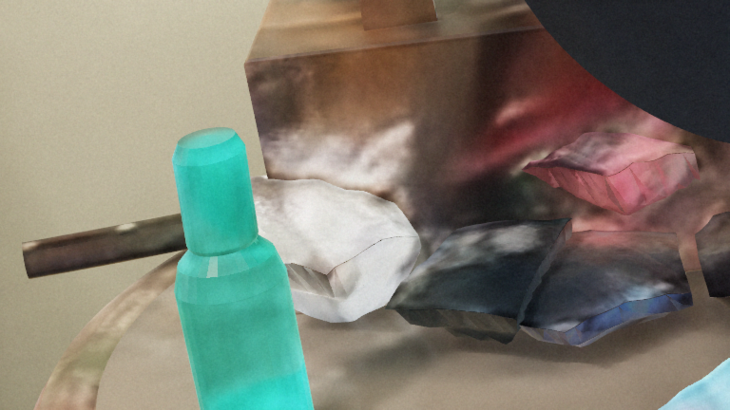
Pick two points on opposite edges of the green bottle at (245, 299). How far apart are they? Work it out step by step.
Actual size ≈ 4.4 cm
Endpoints: (178, 313), (290, 291)
Size in pixels = √((290 − 178)² + (313 − 291)²) = 114 px
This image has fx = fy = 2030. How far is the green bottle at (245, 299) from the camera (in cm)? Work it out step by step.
Distance from the camera = focal length × actual size ÷ size in pixels = 2030 × 4.4 ÷ 114 = 78.4 cm
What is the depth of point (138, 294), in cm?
96.4
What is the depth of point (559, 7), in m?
0.37
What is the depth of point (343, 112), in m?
0.88
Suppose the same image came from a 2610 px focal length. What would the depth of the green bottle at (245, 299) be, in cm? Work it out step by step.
Distance from the camera = focal length × actual size ÷ size in pixels = 2610 × 4.4 ÷ 114 = 100.7 cm
